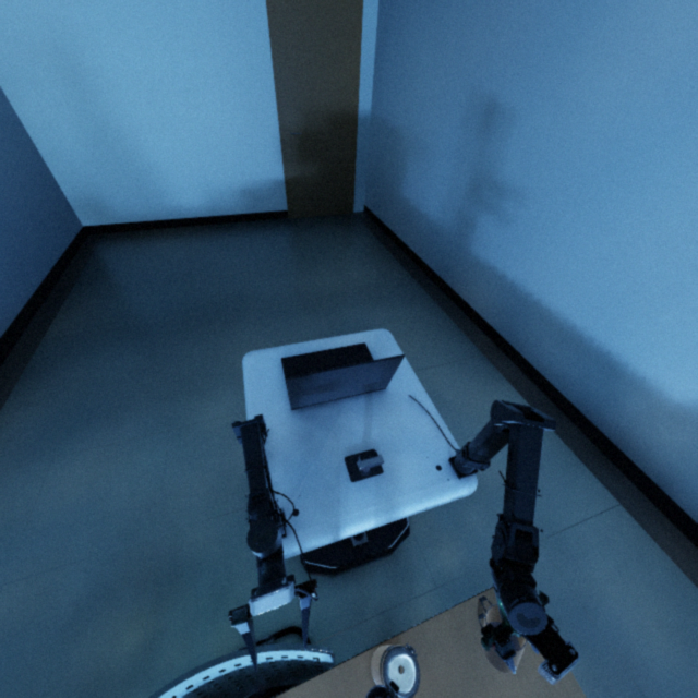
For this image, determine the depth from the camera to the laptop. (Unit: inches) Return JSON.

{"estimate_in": 47.3}

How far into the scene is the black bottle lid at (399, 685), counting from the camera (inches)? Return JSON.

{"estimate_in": 19.0}

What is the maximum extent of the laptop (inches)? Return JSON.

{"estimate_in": 14.9}

